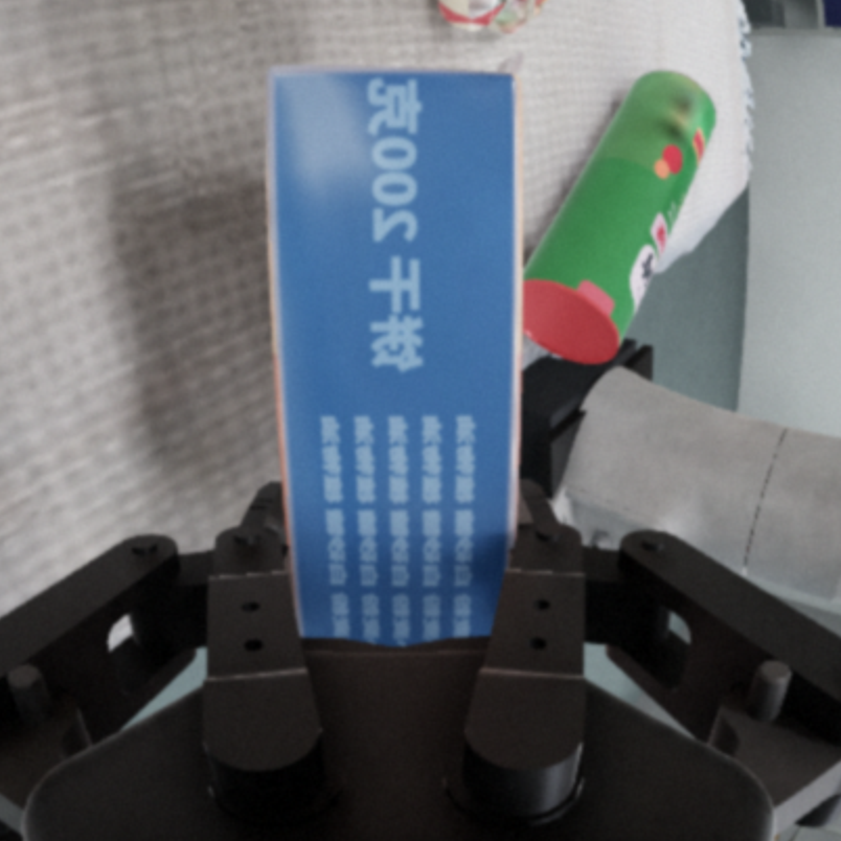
<question>how wide is the green chips can at (624, 243), more than 1.4 inches? True or false?</question>
<answer>true</answer>
